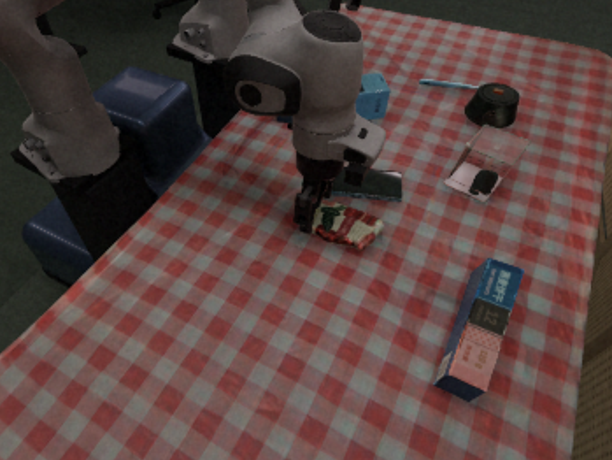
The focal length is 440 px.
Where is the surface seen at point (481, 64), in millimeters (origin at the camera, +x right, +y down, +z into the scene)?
(412, -400, 1138)

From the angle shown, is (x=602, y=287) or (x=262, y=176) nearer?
(x=262, y=176)

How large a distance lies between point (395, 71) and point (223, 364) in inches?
32.75

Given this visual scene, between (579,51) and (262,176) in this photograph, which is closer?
(262,176)

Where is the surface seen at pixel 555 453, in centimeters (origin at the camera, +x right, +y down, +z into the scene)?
(29.3, 27.0, 57.0)

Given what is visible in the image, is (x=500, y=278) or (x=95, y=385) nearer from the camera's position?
(x=95, y=385)

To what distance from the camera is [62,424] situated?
0.538m

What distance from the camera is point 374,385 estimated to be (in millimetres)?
606

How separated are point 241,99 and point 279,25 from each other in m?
0.112

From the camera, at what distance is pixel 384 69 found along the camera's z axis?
1116 millimetres

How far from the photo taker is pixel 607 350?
117.4 cm

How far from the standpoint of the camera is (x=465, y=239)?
2.557ft

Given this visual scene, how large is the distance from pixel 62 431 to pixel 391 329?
477 millimetres

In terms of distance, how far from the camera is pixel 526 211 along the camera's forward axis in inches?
32.58

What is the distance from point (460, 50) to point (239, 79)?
0.827 metres

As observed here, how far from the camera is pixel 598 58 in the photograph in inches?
45.73

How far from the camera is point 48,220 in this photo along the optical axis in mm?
1212
